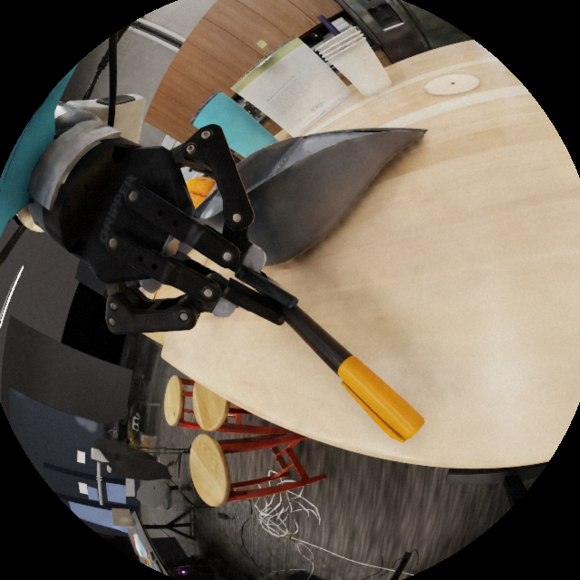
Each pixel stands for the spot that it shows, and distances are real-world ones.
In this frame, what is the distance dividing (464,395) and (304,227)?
0.144 meters

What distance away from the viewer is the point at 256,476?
1.133m

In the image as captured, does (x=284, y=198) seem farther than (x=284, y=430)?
No

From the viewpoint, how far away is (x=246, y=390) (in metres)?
0.161

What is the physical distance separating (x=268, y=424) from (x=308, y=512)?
0.688m

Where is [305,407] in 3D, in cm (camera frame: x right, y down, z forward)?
(1.0, 7.2, 11.7)

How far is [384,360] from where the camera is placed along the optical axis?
97mm

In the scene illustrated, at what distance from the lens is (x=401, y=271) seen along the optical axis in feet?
0.358

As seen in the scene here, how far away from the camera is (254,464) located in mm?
1199

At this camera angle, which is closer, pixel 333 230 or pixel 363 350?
pixel 363 350

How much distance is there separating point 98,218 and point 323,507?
4.803 ft

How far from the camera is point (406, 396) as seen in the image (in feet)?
0.267

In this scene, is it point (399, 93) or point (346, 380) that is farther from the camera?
point (399, 93)

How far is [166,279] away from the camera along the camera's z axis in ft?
0.298

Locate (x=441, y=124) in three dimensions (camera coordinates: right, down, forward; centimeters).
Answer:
(13.4, -14.6, 11.5)

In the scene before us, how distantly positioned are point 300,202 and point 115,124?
6.26 inches

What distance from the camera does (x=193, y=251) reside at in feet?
1.667
